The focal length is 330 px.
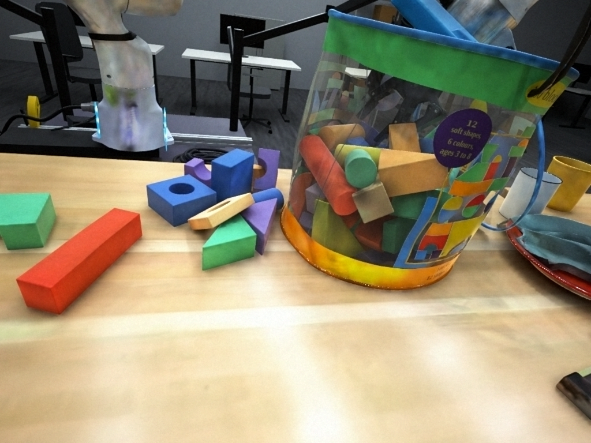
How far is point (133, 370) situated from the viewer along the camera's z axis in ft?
0.98

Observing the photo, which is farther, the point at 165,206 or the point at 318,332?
the point at 165,206

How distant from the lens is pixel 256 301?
39.1 cm

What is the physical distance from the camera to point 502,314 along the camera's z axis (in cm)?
43.7

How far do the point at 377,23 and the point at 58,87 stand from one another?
1.06 meters

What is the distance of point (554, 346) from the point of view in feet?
1.32

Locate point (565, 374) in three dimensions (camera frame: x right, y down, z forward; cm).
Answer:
(29.9, 16.9, 36.9)

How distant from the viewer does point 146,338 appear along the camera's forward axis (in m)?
0.33

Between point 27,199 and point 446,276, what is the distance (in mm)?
580

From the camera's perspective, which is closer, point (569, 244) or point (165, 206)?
point (165, 206)

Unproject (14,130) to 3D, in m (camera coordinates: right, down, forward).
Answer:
(-0.702, -0.228, 0.832)

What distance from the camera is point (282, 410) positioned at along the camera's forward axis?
0.29m

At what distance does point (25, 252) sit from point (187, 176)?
0.24 metres

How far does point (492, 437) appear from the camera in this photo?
0.975 feet

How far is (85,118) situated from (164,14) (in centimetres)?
46.7

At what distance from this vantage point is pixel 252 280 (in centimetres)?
42.1

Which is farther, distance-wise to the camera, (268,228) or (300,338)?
(268,228)
